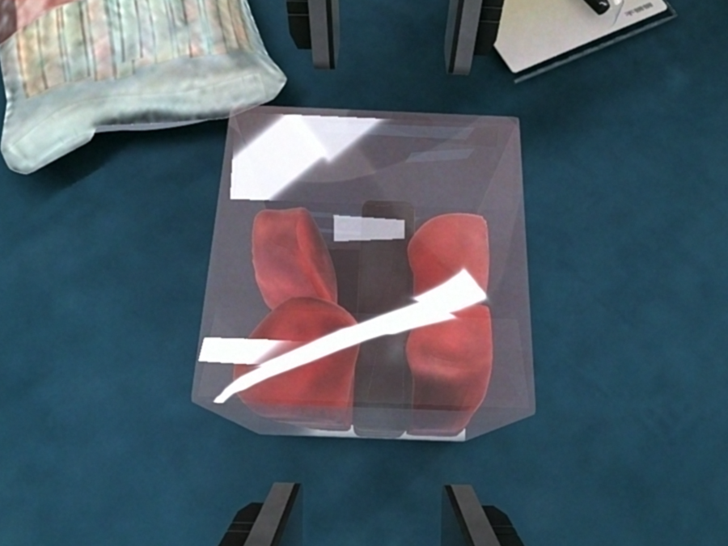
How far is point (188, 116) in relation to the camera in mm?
261

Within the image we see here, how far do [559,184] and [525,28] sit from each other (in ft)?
0.283

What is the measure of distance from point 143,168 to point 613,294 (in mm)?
218

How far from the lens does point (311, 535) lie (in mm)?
224

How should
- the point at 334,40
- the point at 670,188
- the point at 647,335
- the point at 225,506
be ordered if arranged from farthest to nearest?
the point at 670,188 > the point at 647,335 > the point at 225,506 > the point at 334,40

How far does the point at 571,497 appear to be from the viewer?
0.229 m

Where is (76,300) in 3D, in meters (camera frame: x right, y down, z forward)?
(-0.121, 0.012, 0.254)

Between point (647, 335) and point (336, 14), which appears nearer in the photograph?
point (336, 14)

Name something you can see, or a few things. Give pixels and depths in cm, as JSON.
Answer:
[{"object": "razor blister pack", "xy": [578, 19], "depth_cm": 30.0}]

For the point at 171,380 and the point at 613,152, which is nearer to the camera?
the point at 171,380

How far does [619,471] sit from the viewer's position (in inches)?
9.15

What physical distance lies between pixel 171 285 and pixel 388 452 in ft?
0.377

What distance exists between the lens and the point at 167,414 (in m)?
0.239

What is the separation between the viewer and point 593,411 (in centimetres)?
24.0

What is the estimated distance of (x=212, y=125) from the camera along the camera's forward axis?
28.3 centimetres

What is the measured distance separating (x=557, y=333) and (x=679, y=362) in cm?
5.1

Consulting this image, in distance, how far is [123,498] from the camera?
0.748 feet

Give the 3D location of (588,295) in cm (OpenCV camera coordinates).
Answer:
(9.8, 1.0, 25.6)
